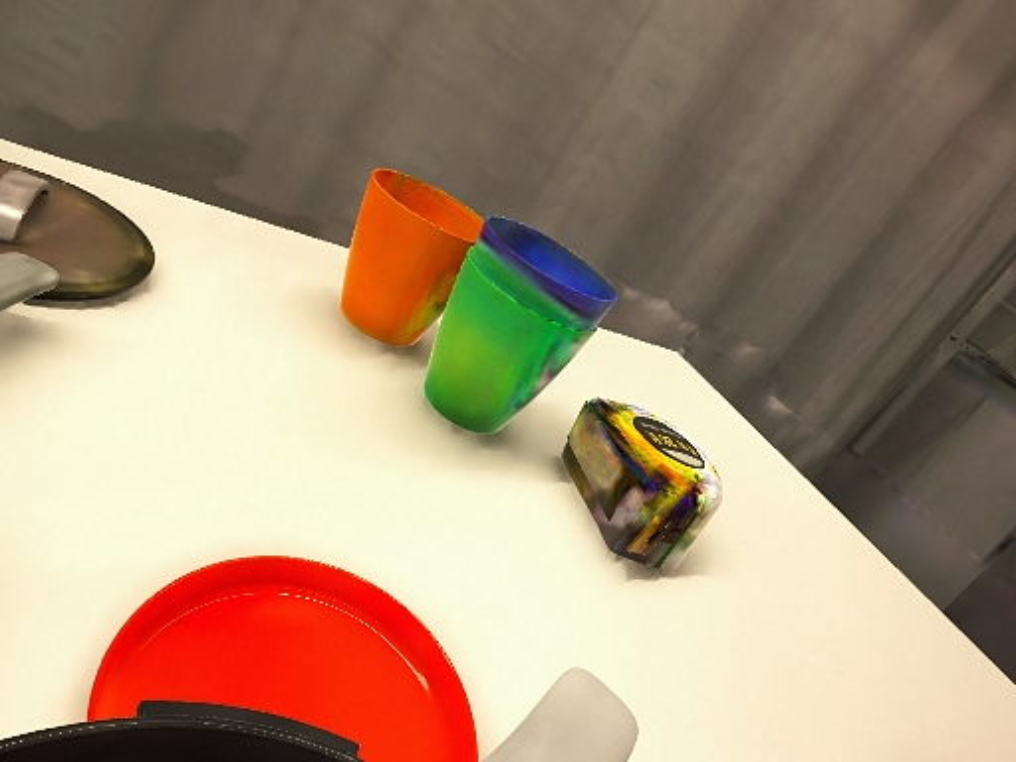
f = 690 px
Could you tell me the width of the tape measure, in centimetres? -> approx. 8.5 centimetres
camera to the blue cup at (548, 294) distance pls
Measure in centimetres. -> approx. 31.5 centimetres
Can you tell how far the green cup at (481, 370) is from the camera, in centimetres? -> approx. 33.8 centimetres
